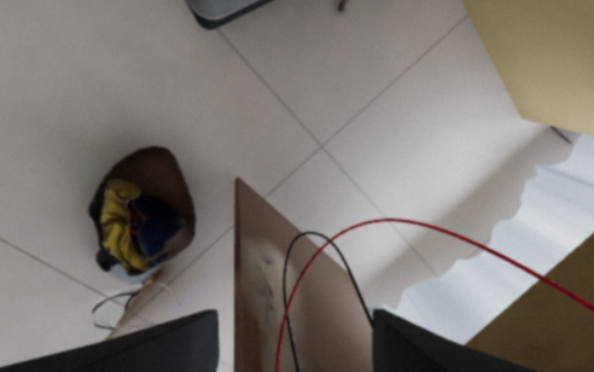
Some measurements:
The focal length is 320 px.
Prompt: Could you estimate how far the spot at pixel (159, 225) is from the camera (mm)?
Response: 761

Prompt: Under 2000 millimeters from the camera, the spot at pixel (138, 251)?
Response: Yep.

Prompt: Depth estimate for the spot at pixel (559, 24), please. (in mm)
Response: 578

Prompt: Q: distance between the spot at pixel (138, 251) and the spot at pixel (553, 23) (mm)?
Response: 1041

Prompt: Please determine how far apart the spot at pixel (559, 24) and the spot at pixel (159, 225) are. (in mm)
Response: 948

